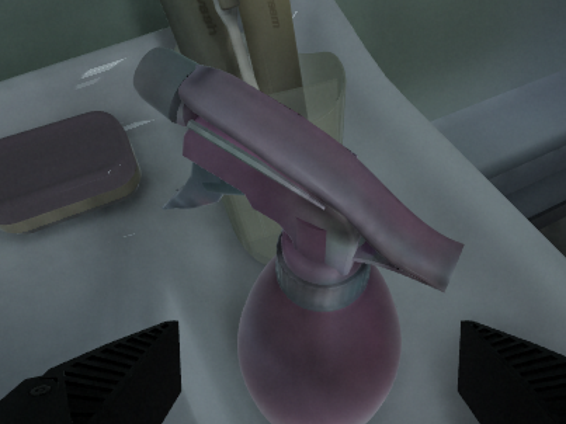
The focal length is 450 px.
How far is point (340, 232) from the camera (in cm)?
11.7
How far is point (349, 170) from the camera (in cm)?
11.3
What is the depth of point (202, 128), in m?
0.111
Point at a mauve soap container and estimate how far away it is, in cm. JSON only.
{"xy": [25, 187], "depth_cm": 29.8}
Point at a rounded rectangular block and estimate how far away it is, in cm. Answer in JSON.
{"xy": [33, 222], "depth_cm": 30.5}
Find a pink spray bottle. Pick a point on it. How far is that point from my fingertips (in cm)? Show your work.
Where the fingertips would meet: pixel (318, 332), depth ~ 18.8 cm
Pink spray bottle: pixel (323, 357), depth ~ 16.5 cm
Ahead = object depth - fingertip depth = 16.5 - 18.8 = -2.3 cm
Right of the fingertips ~ 0.1 cm
Down from the fingertips ~ 0.4 cm
Straight-line distance = sqrt(ahead**2 + right**2 + down**2) = sqrt((-2.3)**2 + 0.1**2 + 0.4**2) = 2.3 cm
